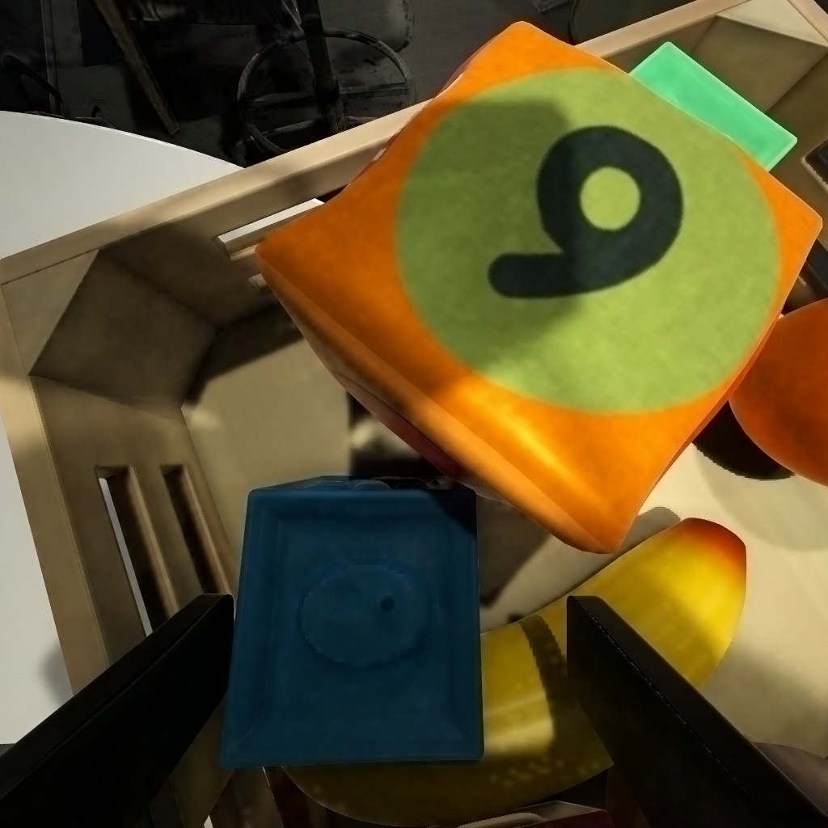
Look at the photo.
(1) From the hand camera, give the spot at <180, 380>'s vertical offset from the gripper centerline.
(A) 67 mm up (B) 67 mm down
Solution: A
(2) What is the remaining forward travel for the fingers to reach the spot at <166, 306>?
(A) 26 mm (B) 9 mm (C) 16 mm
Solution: A
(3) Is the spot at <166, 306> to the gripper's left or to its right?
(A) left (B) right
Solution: A
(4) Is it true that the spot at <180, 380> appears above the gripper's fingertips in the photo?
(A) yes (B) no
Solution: A
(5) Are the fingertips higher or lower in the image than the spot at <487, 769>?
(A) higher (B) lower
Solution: A
